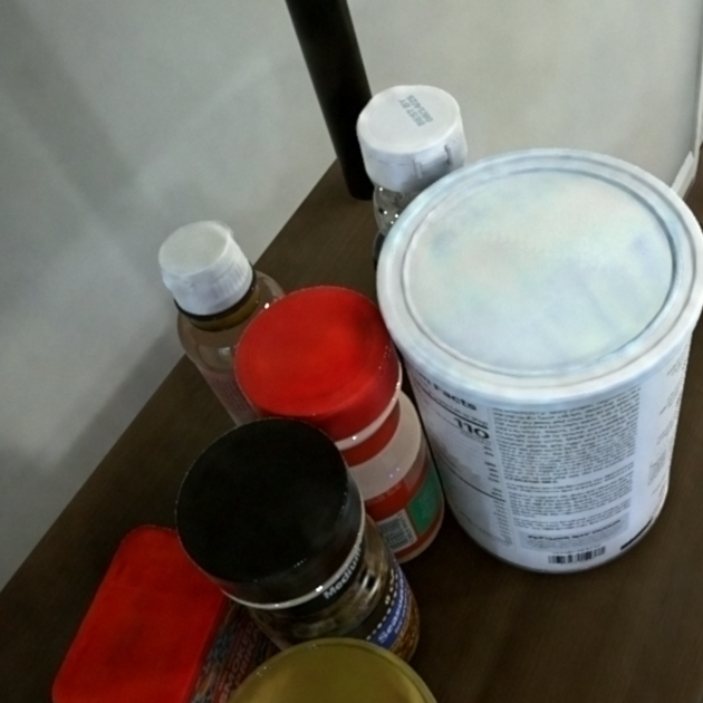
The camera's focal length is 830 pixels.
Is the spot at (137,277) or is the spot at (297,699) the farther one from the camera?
The spot at (137,277)

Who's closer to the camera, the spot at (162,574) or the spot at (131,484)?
The spot at (162,574)

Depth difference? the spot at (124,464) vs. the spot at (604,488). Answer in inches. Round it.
Around 6 inches

